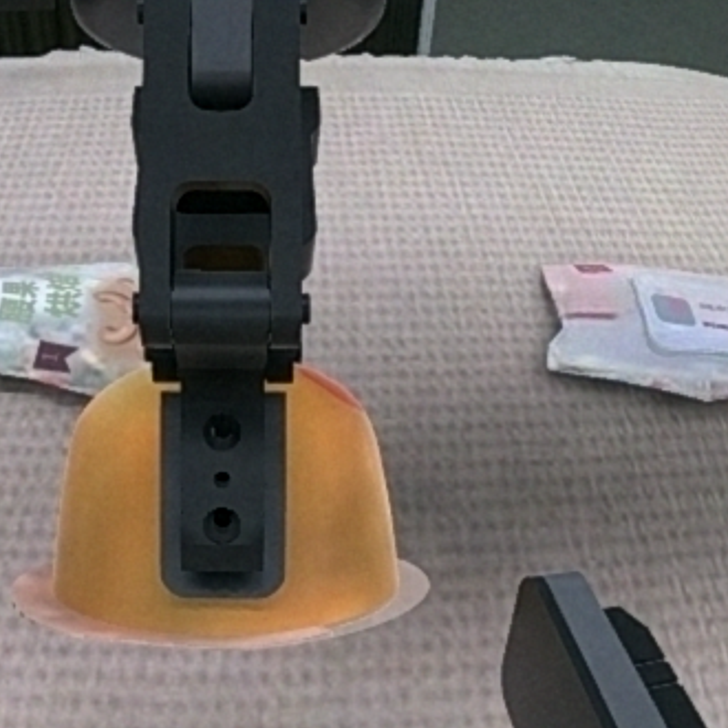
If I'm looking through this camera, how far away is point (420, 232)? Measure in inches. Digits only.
20.6

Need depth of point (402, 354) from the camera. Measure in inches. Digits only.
17.9

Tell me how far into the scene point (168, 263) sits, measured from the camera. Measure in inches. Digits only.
4.9

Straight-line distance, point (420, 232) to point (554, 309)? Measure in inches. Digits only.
3.8

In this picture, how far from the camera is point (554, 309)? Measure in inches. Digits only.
19.2

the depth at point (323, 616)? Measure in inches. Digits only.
6.3

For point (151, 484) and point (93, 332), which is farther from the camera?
point (93, 332)

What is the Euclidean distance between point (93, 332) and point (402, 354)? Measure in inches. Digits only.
6.2

